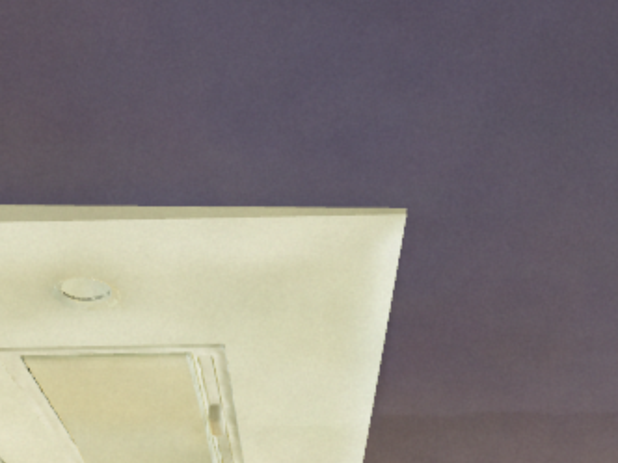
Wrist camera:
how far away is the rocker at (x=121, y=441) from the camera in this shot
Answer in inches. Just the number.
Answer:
6.1
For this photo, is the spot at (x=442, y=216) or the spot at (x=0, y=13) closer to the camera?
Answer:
spot at (x=0, y=13)
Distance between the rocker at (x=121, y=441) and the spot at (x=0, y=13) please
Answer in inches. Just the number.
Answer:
3.7
